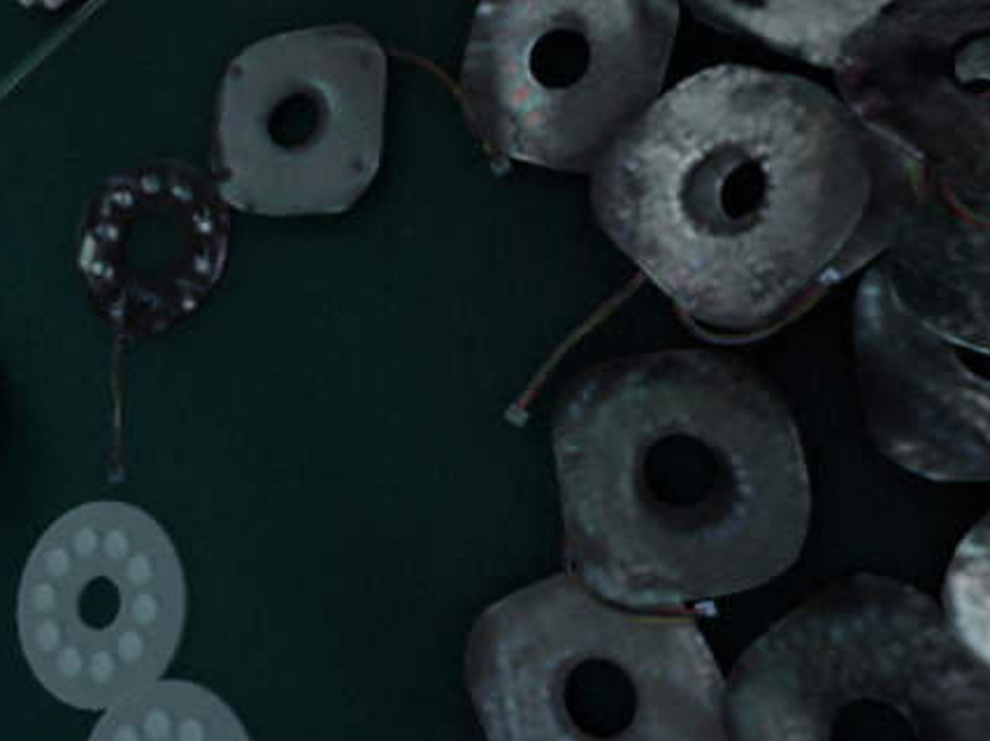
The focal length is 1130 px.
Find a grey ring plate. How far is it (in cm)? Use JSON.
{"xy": [702, 268], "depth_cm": 27.2}
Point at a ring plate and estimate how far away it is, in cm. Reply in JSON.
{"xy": [782, 5], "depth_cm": 28.3}
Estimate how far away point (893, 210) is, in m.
0.26
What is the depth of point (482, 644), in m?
0.28
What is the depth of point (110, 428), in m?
0.34
